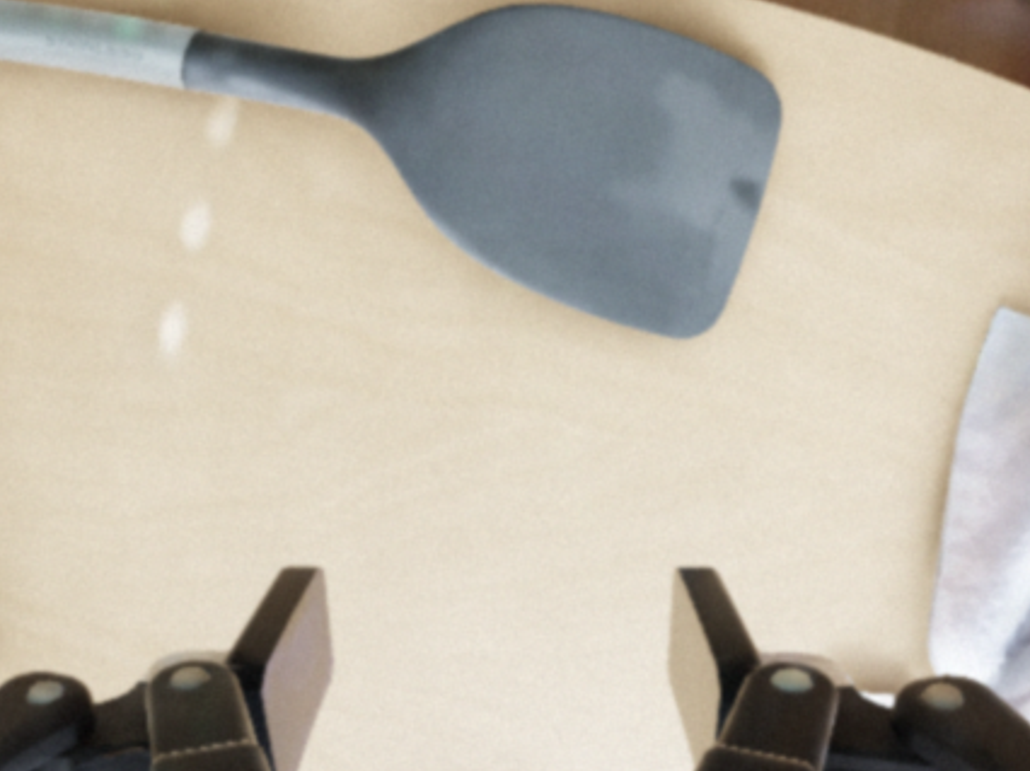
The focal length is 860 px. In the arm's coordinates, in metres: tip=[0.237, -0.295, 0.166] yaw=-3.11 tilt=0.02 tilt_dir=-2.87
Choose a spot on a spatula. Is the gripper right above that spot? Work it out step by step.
Spatula: pixel (615, 218)
Spot straight below the gripper: (501, 430)
Offset right in the image ~ 0.033 m
Offset up in the image ~ 0.066 m
Image right, in the arm's axes = (cos(yaw), sin(yaw)) = (cos(-3.11), sin(-3.11)) = (-1.000, -0.032)
Image up, in the arm's axes = (-sin(yaw), cos(yaw)) = (0.032, -1.000)
Move = offset right * image right + offset up * image up = 0.033 * (-1.000, -0.032) + 0.066 * (0.032, -1.000) = (-0.031, -0.067) m
New position = tip + move = (0.237, -0.295) + (-0.031, -0.067) = (0.206, -0.362) m
Length of the move = sqrt((-0.031)**2 + (-0.067)**2) = 0.074 m
Lined up (within 0.02 m)? 0.074 >= 0.02, so no
